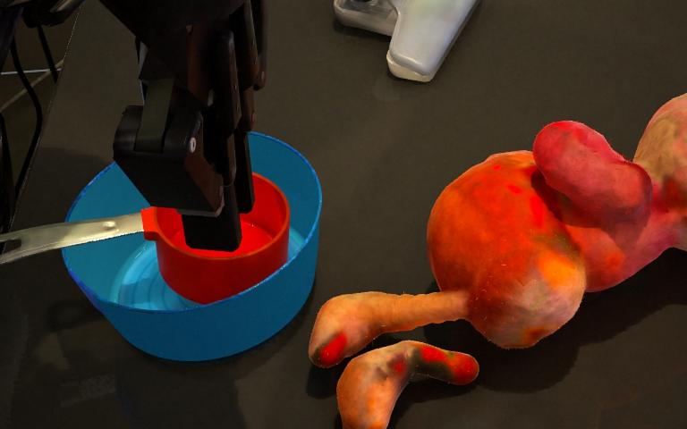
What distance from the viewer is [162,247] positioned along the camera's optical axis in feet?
2.93

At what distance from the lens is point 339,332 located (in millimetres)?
850

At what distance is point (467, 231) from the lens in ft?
2.72

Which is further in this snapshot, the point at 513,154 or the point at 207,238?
the point at 513,154

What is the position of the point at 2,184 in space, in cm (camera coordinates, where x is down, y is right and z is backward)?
(-2.0, -22.4, -130.9)

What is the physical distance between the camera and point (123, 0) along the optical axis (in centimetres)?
68.9

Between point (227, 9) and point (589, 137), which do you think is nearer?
point (227, 9)

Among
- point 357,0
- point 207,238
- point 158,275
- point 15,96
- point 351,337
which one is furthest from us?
point 15,96

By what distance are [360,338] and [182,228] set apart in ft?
0.40

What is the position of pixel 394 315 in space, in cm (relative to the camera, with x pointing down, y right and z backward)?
(4.3, 2.2, -85.1)

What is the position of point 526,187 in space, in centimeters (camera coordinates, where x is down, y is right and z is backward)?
(-1.1, 7.6, -83.3)

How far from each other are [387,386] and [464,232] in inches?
2.81

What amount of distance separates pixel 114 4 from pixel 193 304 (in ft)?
0.81

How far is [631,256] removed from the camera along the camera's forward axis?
83.4cm

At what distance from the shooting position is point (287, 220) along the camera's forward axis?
35.33 inches

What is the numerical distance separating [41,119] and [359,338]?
719 mm

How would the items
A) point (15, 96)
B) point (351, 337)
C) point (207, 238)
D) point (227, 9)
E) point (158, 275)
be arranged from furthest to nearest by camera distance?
point (15, 96)
point (158, 275)
point (351, 337)
point (207, 238)
point (227, 9)

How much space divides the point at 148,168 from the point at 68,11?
0.286 feet

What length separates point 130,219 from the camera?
89.7 cm

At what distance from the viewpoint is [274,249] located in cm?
89.0

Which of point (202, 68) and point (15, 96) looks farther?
point (15, 96)

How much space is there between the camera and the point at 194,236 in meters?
0.79
